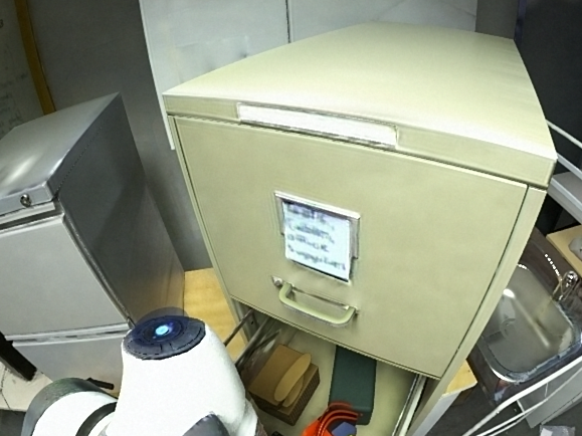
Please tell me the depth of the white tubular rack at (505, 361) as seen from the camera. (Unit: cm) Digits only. 90.2
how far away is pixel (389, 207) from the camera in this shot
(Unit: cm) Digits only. 26.8
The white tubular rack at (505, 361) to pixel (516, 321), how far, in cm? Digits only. 18.6
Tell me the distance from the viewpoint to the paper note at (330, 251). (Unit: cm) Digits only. 33.1
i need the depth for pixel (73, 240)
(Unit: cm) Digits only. 47.9
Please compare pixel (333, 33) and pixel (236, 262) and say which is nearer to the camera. pixel (236, 262)
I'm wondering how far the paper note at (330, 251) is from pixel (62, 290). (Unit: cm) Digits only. 53.0
